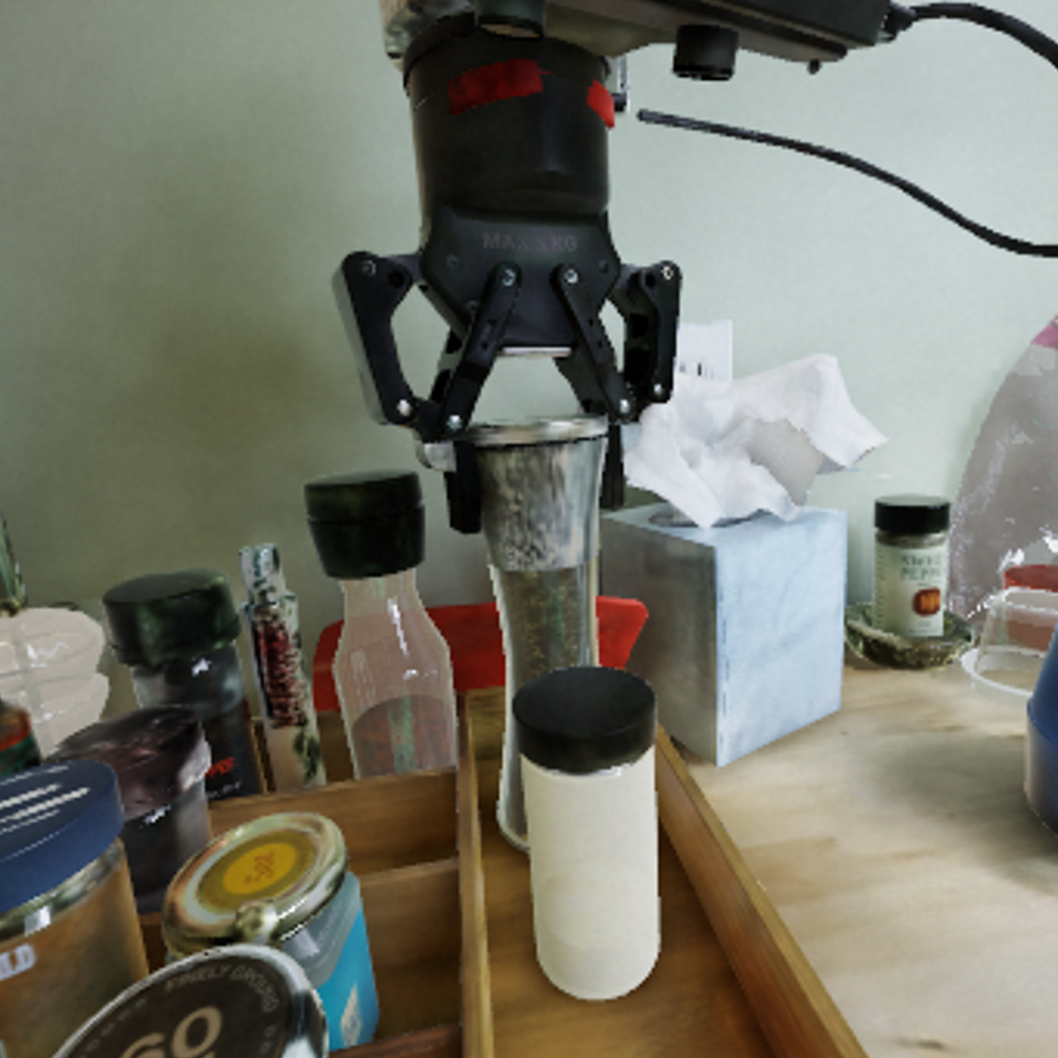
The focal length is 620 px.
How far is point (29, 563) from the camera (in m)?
0.400
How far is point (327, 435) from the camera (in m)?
0.415
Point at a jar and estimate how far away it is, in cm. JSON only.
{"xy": [575, 935], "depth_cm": 21.0}
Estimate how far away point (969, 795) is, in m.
0.318
